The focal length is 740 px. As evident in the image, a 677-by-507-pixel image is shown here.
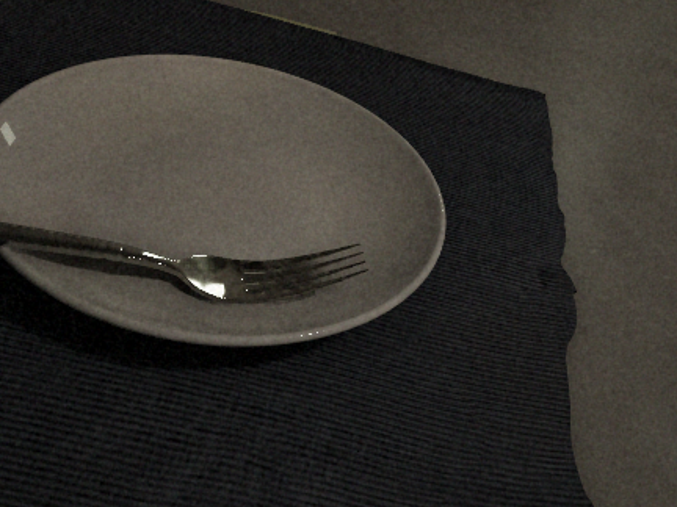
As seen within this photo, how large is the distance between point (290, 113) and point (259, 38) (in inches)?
4.37

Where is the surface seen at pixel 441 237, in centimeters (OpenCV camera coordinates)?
(4.4, -0.7, 31.7)

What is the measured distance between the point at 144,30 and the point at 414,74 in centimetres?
16.8

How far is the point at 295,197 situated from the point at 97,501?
0.531 ft

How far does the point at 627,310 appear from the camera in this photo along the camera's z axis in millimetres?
351

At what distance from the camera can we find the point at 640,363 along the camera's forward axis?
0.32m

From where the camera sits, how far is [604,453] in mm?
282

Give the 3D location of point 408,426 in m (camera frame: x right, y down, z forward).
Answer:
(0.026, 0.064, 0.270)

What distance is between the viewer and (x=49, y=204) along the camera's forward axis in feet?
1.00

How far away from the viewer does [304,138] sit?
1.250 ft

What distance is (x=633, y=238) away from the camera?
39.9 cm

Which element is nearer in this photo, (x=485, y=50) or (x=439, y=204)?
(x=439, y=204)

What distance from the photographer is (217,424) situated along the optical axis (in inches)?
10.08

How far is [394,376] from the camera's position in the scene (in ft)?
0.94

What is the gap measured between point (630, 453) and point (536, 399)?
42mm

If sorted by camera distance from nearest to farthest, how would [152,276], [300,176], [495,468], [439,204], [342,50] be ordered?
[495,468] < [152,276] < [439,204] < [300,176] < [342,50]

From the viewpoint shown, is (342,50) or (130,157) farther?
(342,50)
